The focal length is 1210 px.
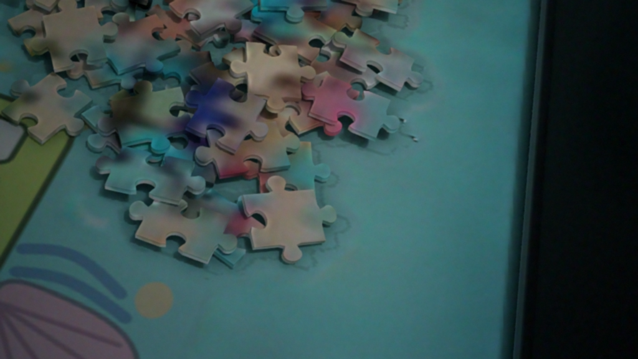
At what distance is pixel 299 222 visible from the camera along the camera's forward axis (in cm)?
28.3

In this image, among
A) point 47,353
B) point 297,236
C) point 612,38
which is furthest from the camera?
point 612,38

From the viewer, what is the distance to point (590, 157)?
0.30 meters

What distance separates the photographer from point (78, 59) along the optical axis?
309mm

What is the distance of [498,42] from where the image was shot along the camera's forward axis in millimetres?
336

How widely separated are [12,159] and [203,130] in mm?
46

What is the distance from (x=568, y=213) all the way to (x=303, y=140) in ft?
0.22

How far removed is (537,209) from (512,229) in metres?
0.01

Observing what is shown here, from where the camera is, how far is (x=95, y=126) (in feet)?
0.96

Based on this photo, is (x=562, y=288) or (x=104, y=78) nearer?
(x=562, y=288)

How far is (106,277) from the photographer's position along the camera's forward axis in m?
0.27

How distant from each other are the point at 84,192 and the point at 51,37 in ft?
0.15

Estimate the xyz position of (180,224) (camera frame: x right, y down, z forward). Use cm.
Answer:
(-3.2, 1.0, 27.7)

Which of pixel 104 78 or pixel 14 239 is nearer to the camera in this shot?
pixel 14 239

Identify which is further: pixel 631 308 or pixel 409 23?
pixel 409 23

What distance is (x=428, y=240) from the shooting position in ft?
0.95

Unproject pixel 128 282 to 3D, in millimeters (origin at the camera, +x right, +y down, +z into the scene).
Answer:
(-43, 23, 271)

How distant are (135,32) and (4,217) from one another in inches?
2.46

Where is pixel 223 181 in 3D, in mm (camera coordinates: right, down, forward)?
(-23, 0, 293)

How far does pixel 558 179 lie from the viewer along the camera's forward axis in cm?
29.5

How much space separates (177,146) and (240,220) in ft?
0.09

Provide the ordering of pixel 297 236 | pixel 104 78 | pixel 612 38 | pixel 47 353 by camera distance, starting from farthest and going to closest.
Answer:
pixel 612 38 → pixel 104 78 → pixel 297 236 → pixel 47 353

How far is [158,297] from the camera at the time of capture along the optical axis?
270mm
